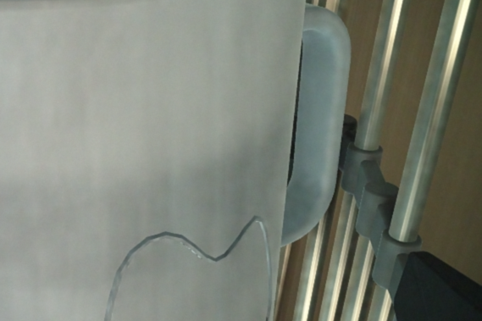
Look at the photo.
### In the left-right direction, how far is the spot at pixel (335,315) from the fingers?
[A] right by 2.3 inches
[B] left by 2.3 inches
[A] right by 2.3 inches

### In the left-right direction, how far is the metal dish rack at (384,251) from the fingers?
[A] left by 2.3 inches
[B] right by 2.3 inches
[B] right by 2.3 inches

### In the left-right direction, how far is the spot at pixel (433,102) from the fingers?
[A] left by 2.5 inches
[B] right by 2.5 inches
[B] right by 2.5 inches

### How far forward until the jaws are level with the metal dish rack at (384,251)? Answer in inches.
1.0 inches

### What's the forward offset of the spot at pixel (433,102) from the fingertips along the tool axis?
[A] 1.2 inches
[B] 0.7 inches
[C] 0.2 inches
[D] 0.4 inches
[A] 1.2 inches

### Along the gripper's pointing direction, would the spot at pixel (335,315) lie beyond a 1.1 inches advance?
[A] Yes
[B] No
[A] Yes

